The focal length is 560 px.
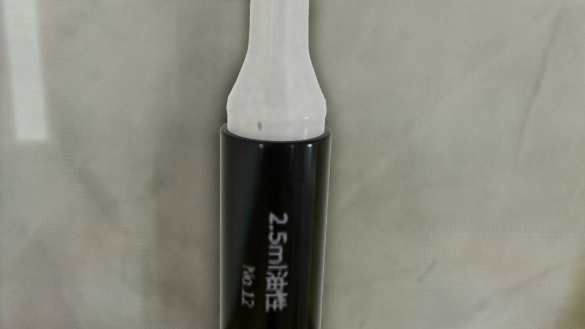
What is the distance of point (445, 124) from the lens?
0.091 meters

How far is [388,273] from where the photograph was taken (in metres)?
0.098

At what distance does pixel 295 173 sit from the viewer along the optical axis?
0.225 feet

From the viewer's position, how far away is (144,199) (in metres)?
0.095

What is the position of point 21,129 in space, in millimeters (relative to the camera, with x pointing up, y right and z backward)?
(6, -45, -92)

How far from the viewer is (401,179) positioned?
0.307ft

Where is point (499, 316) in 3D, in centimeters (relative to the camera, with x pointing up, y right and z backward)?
(-2.7, 3.7, -10.0)

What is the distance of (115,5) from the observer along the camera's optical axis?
0.086m

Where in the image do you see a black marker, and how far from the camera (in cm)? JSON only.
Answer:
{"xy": [273, 264], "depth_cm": 7.2}

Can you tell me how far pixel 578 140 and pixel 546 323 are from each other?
3.4 centimetres

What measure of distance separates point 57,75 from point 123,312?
0.142ft

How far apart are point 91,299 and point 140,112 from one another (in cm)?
3.6

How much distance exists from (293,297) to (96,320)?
4.6 centimetres

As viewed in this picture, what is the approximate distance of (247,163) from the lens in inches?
2.69

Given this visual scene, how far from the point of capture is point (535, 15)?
0.086 metres
